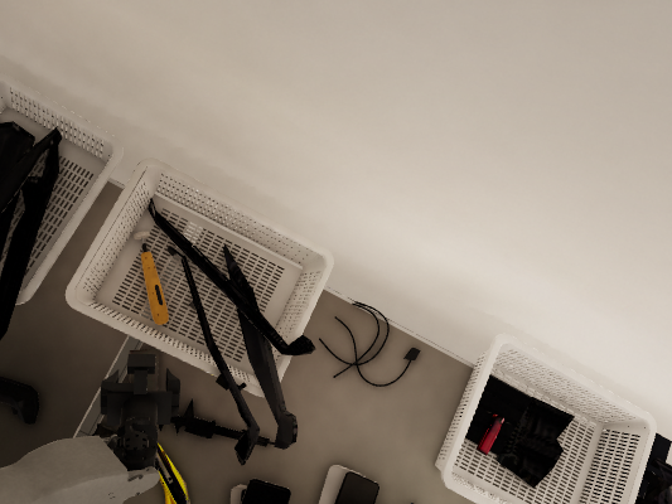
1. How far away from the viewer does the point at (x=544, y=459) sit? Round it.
52 inches.
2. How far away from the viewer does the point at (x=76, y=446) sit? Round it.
35 inches.
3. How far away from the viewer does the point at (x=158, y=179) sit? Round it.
46 inches.
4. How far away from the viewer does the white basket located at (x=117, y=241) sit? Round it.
45 inches.
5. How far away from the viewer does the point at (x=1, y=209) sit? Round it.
42 inches.
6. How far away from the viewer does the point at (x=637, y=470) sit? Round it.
50 inches.
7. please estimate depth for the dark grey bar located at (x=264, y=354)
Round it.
44 inches.
